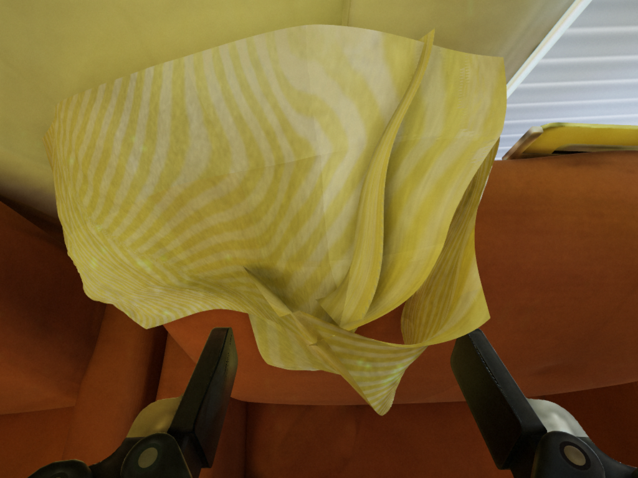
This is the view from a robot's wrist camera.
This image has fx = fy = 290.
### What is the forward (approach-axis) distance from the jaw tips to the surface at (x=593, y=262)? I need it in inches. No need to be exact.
about 3in

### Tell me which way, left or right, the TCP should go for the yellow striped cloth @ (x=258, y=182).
left

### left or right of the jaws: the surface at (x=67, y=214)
left

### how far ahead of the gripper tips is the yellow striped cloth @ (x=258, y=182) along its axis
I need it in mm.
about 36mm

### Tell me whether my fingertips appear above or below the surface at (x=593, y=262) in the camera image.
below

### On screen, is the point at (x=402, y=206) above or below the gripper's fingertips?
above

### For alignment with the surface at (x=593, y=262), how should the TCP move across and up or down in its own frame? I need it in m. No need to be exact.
right 0.19m and down 0.03m

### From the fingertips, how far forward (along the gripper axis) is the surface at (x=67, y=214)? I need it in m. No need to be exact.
about 0.07m

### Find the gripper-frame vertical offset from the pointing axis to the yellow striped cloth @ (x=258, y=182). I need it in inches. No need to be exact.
up 2in

